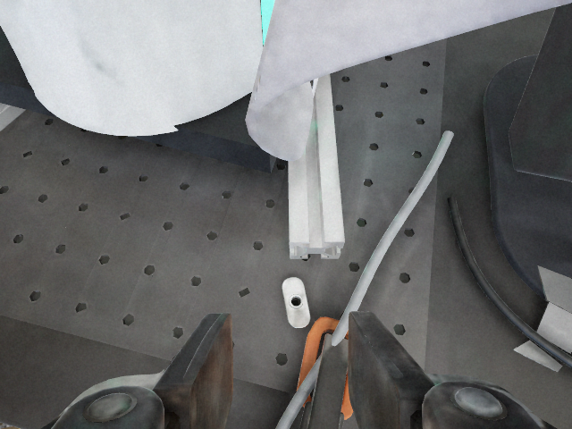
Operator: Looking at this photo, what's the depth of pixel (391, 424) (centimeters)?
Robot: approx. 5.1 centimeters
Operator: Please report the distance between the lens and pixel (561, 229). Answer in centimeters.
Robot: approx. 18.8 centimeters
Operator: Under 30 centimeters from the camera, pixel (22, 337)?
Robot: yep
